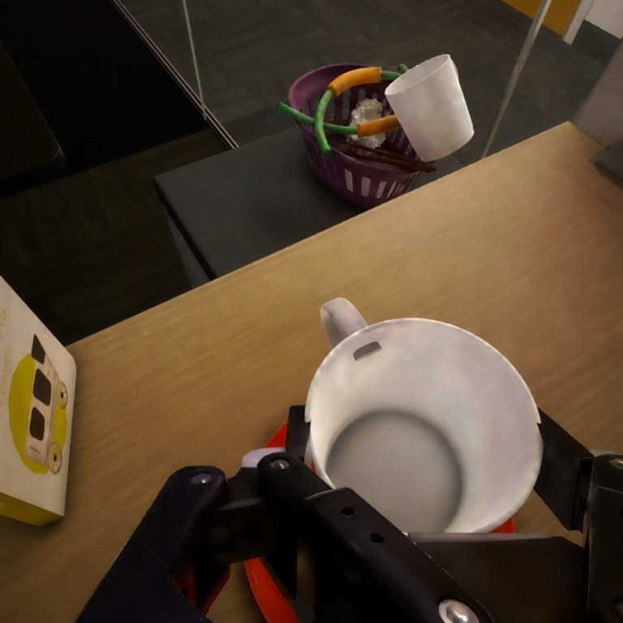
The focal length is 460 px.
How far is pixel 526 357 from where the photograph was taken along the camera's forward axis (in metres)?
0.291

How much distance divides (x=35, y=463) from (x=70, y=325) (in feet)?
3.462

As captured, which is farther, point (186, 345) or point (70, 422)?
point (186, 345)

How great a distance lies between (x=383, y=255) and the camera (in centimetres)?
33.3

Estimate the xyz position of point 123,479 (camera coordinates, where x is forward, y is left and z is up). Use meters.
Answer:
(0.244, 0.100, -0.089)

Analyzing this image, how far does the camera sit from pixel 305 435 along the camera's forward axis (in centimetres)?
13.5

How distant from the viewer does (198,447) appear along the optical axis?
254mm

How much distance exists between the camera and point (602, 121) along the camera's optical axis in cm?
41.0

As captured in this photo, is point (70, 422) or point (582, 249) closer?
point (70, 422)

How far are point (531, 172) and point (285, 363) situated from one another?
272 millimetres

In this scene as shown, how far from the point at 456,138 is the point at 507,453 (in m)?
0.407

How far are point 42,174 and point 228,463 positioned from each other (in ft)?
0.994

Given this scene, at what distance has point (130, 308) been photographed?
118.5cm

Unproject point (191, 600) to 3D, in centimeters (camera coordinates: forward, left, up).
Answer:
(9.1, 2.4, -5.7)

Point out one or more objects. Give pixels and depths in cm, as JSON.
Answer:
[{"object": "white cup", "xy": [421, 101], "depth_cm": 46.2}]

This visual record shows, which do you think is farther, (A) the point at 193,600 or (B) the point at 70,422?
(B) the point at 70,422

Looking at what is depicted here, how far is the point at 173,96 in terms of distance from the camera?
1.687m

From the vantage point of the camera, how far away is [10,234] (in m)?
1.306
